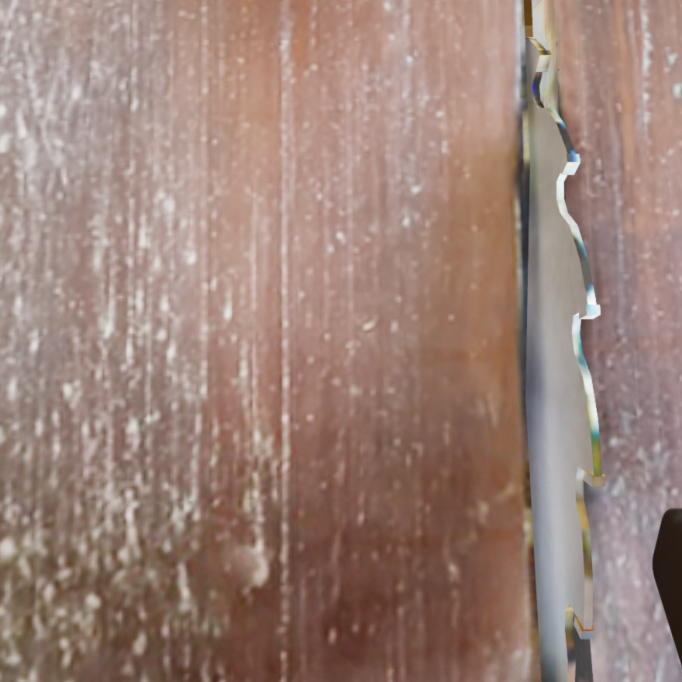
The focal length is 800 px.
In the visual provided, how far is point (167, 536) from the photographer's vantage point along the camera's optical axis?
0.210 meters

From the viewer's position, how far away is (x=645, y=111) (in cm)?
22.9

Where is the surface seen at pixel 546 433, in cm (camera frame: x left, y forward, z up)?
(-5.6, 21.9, -2.5)

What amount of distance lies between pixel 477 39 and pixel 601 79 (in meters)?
0.037

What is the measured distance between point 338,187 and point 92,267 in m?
0.071

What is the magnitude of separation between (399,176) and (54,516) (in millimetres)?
131

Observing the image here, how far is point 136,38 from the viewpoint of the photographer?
0.736ft

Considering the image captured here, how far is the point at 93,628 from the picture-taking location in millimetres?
207

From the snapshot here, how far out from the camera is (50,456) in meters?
0.211

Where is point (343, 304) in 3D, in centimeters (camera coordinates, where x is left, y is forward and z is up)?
(-0.1, 21.9, 1.0)

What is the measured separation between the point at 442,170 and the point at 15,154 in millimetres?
119

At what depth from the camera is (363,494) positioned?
0.702ft

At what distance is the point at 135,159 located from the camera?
221 mm

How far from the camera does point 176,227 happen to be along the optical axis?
219 millimetres

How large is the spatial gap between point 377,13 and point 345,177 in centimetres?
4.9

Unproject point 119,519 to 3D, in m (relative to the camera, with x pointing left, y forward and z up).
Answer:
(0.058, 0.210, -0.047)

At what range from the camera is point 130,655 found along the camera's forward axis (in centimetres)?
20.6

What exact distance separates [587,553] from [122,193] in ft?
0.500
